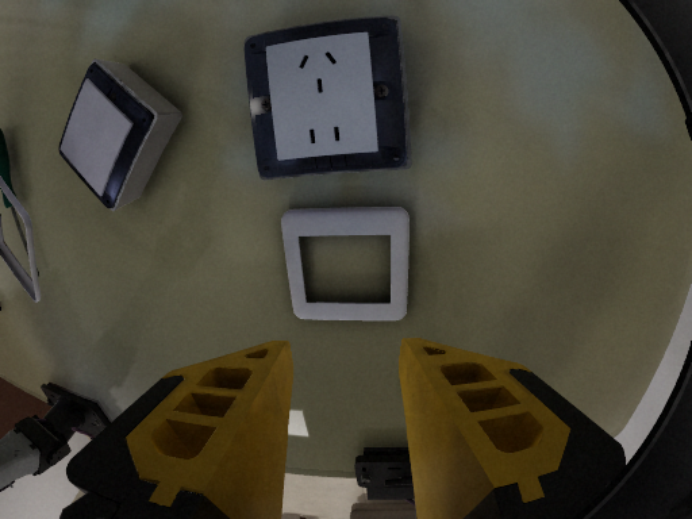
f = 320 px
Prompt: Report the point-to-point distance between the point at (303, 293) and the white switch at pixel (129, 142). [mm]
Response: 166 millimetres

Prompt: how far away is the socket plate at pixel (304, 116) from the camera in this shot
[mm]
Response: 151 millimetres

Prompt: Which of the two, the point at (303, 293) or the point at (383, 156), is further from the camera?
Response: the point at (303, 293)

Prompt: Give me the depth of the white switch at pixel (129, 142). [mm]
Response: 168 millimetres

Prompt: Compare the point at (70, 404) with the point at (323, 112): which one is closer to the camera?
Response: the point at (323, 112)

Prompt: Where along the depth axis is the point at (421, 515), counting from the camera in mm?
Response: 64 millimetres

